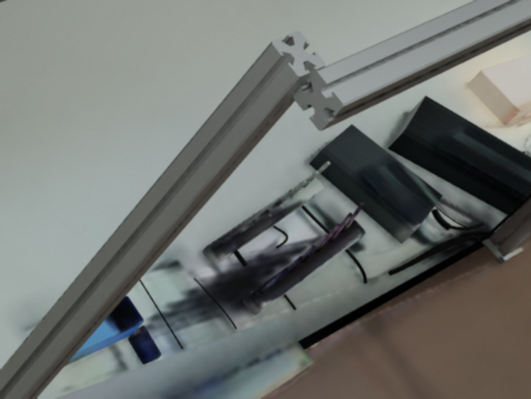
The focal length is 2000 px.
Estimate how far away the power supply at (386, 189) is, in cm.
355.7
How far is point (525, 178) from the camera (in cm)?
377.0
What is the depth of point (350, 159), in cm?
355.9
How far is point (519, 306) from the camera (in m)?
3.626
